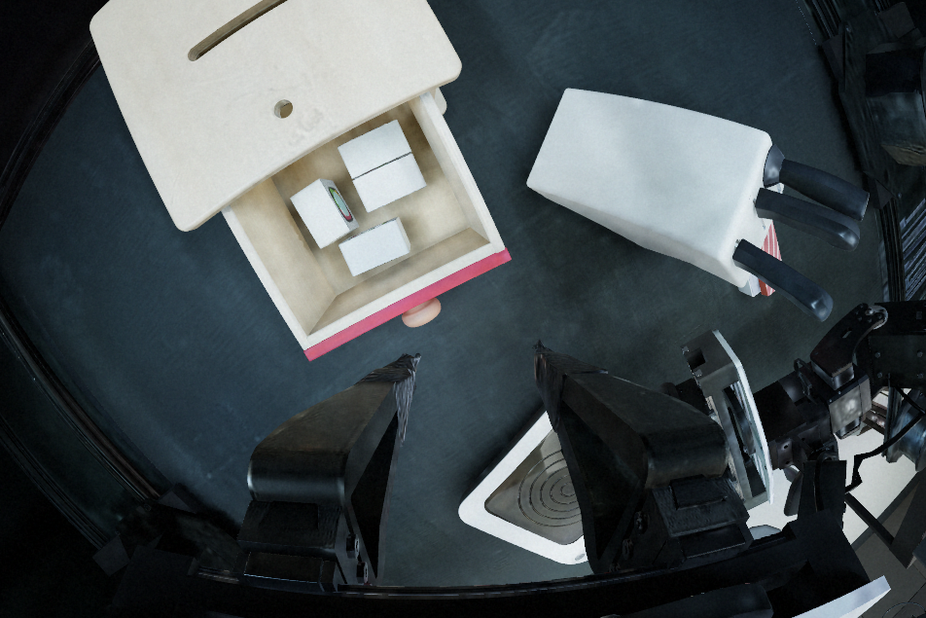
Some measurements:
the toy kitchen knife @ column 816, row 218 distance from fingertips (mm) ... 169
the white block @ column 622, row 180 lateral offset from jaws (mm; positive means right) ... 83
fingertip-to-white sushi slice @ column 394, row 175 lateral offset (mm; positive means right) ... -40
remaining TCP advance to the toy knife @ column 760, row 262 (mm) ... 25
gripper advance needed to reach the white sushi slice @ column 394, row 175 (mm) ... 113
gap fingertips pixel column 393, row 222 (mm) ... 118
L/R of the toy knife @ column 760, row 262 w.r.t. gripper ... right
